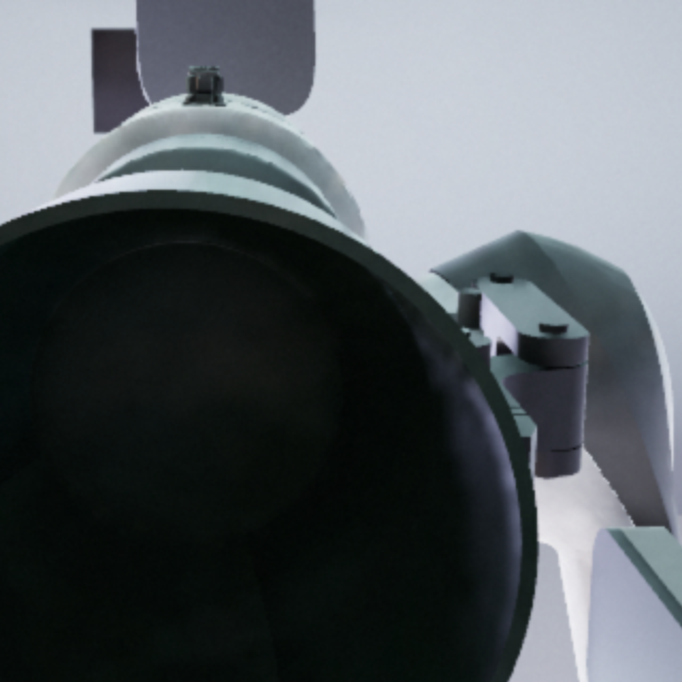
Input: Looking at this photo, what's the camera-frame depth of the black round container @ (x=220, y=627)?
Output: About 19.0 cm from the camera.
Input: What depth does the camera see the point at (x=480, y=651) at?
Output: Depth: 14.4 cm.
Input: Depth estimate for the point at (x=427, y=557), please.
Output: Around 17.2 cm.
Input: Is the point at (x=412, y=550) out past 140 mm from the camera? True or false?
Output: True.
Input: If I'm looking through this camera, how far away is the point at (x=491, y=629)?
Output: Depth: 14.3 cm.
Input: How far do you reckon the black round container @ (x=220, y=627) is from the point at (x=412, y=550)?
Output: Straight line: 3.3 cm.
